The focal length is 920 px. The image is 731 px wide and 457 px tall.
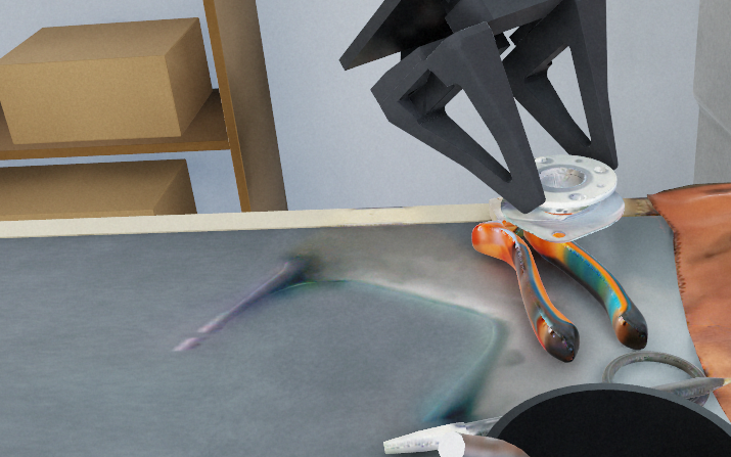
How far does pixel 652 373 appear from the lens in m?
0.435

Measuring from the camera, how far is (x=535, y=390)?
433 millimetres

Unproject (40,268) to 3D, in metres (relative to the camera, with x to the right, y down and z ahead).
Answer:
(-0.205, 0.025, 0.583)

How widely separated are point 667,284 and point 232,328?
238mm

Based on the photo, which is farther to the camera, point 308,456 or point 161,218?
point 161,218

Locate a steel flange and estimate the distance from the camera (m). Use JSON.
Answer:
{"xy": [601, 209], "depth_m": 0.393}

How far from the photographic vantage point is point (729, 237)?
518 millimetres

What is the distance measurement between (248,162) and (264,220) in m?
1.393

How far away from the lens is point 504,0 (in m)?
0.377

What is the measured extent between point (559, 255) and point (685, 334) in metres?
0.081

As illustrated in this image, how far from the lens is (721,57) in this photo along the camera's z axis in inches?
39.60

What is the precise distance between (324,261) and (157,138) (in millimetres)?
1477

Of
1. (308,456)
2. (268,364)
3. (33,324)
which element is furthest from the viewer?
(33,324)

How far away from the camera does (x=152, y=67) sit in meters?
1.882

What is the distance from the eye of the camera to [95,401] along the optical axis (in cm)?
45.9

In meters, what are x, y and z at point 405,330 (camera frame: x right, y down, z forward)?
(0.021, 0.054, 0.485)

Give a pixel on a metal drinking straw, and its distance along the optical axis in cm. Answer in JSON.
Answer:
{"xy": [489, 449], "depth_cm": 17.7}

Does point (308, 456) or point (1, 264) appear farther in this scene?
point (1, 264)

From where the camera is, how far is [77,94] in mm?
1930
